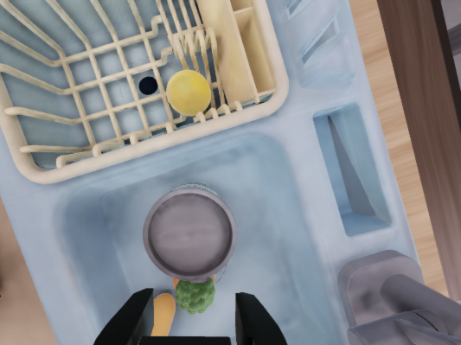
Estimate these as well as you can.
Lining up the fingers on the yellow dish rack @ (257, 67) means moving them five centimetres to the right and sixteen centimetres up.
The straight-line distance between the gripper tips and the surface at (19, 142) is fifteen centimetres.
In this image, the surface at (80, 0) sits on the gripper's left.
Measured sideways from the fingers, the position of the surface at (16, 301) is twenty-five centimetres to the left.
Moving straight along its axis, the tool tip reaches the level of the yellow dish rack @ (257, 67) after three centimetres.
The camera depth at the surface at (16, 301) is twenty-eight centimetres.
Ignoring sideways offset, the surface at (80, 0) is ahead of the fingertips along the approach axis by three centimetres.
